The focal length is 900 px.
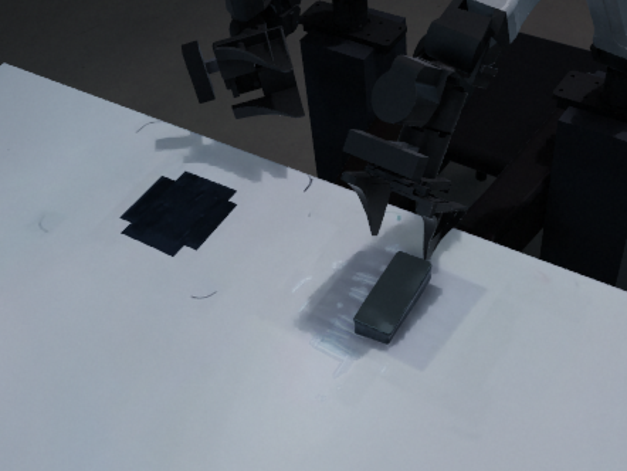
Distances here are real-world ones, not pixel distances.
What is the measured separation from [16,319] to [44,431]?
0.198 m

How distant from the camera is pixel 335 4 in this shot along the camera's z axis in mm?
1640

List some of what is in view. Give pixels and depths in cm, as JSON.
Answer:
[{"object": "black rectangular box", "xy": [383, 298], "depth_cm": 113.8}]

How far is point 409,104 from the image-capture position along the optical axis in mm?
979

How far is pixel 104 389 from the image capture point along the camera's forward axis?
1117 millimetres

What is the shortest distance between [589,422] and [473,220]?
557 millimetres

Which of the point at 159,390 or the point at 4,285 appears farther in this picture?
the point at 4,285

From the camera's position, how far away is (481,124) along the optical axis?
1.851m

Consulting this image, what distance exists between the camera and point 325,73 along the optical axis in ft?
5.616

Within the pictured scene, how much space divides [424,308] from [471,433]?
187 millimetres

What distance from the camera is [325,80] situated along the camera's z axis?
1.725 m

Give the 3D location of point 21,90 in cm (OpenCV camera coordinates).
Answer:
(-52.0, -26.1, 158.1)

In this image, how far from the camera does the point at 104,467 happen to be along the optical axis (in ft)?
3.410

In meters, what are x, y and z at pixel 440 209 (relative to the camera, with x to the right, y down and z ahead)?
(0.141, -0.029, 1.032)

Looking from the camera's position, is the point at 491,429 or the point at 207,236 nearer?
the point at 491,429

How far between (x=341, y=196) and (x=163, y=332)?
0.330m

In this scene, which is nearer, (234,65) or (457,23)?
(457,23)

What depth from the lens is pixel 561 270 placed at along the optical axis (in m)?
1.180
